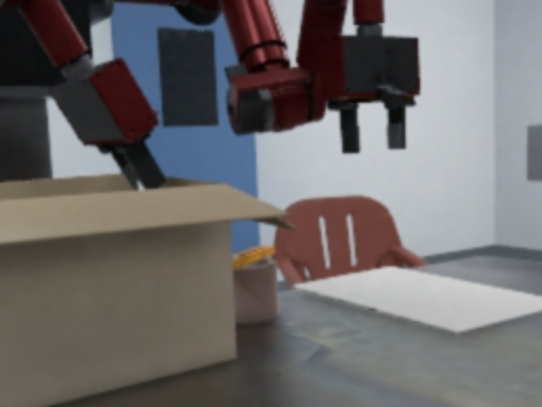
**Question:** Please report the distance between the lens and the white flat sheet at (427, 292). Report lengths in meters. Leave out the unit.
**Answer:** 1.059

**Question:** Need the camera-distance difference: point (272, 34) minus point (112, 240). Report lengths in meters. Leave out the unit.
**Answer:** 0.428

**Question:** What's the camera depth reading for point (1, 254), in meters? Leave out the unit.
**Answer:** 0.621

**Question:** Calculate the distance from the white flat sheet at (427, 292) to the brown cardboard box at (80, 319). Report lengths in meters. Leave out the unit.
**Answer:** 0.580

**Question:** how far between point (1, 254) and point (414, 43)
Report lengths in meters. Leave out the unit.
**Answer:** 0.650

**Question:** Estimate the distance from the camera to the brown cardboard box at (80, 319). Report lengths in meters. Leave out the unit.
**Answer:** 0.670

**Question:** What distance is point (467, 290) from the camera at, in meters? Leave out the unit.
**Answer:** 1.063

**Question:** Are the camera and point (412, 292) separated by more than 0.8 meters?
**Answer:** Yes

